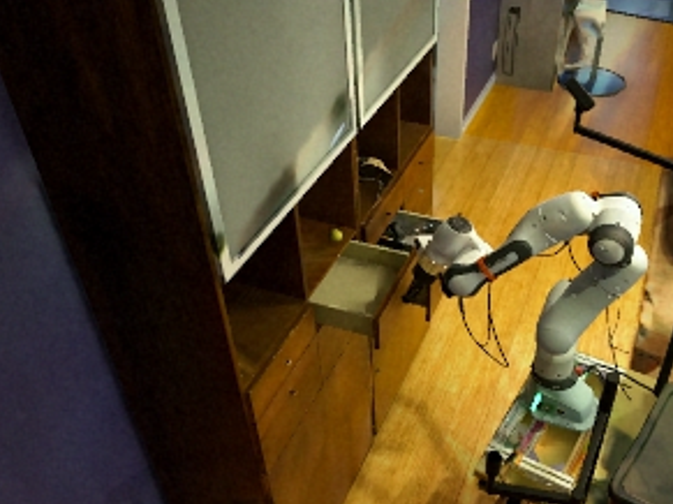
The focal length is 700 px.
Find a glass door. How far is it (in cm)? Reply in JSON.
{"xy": [241, 8], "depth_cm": 133.8}
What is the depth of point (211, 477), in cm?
203.4
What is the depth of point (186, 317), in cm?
159.7
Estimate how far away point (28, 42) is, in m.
1.258
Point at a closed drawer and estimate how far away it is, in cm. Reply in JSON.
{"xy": [394, 190], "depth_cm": 244.4}
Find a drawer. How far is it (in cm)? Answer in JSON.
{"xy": [274, 426], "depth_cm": 190.4}
